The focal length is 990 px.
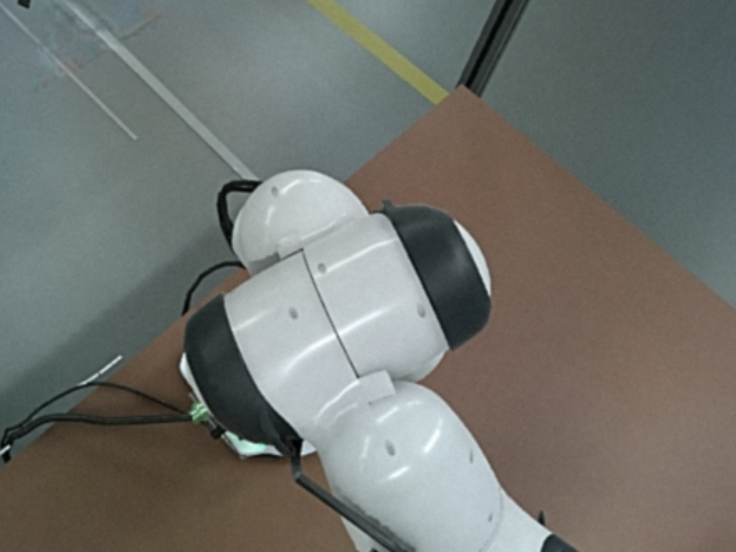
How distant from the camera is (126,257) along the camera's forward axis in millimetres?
2181

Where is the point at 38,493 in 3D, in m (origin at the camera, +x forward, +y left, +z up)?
(1.185, 0.402, -0.265)

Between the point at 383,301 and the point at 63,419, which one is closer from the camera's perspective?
the point at 383,301

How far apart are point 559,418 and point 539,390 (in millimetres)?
47

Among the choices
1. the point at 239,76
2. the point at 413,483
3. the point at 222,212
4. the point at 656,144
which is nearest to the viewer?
the point at 413,483

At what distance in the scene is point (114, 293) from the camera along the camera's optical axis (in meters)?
2.130

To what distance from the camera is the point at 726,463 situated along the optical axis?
4.696ft

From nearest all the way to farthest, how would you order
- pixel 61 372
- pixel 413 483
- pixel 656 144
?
1. pixel 413 483
2. pixel 61 372
3. pixel 656 144

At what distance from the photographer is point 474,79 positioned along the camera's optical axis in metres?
1.686

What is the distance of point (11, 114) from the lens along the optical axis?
2.296 metres

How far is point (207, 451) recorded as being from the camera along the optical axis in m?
1.261

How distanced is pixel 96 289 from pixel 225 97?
62.9cm

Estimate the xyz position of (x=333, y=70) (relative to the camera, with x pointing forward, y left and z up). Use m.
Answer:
(2.591, 0.091, 0.539)

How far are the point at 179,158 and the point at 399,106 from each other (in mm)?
606

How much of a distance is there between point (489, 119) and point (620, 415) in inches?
20.95

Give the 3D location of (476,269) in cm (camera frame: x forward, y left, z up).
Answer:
(65.1, -7.0, 0.4)

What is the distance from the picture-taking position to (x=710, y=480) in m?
1.412

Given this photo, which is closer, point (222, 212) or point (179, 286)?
point (222, 212)

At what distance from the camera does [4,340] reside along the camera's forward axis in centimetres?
202.0

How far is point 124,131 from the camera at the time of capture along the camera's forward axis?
2.343 m

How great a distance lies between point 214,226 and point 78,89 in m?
0.498

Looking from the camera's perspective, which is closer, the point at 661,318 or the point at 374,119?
the point at 661,318

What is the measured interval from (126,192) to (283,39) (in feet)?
2.108
